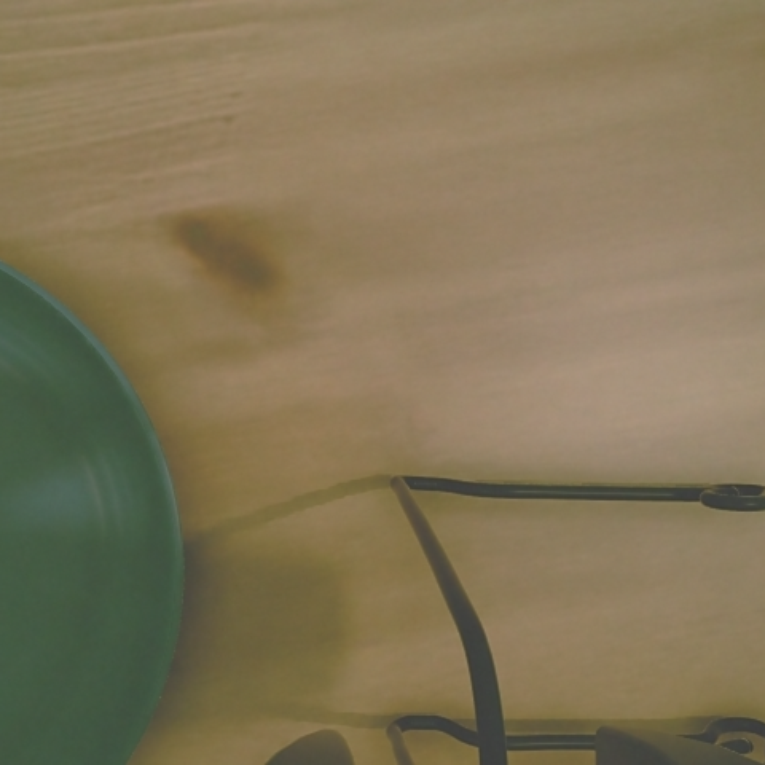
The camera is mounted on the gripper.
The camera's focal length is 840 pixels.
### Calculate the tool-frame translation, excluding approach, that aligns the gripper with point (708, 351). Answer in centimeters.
Move the gripper 10.5 cm to the right and 7.8 cm up.

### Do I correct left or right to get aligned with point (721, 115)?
right

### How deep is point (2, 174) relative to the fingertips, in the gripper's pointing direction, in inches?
About 4.7 in along the axis.

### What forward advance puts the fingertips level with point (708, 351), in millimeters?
Approximately 118 mm.

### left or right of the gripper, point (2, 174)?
Point (2, 174)? left.

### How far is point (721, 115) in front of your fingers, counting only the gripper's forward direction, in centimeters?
Around 11.7 cm forward.

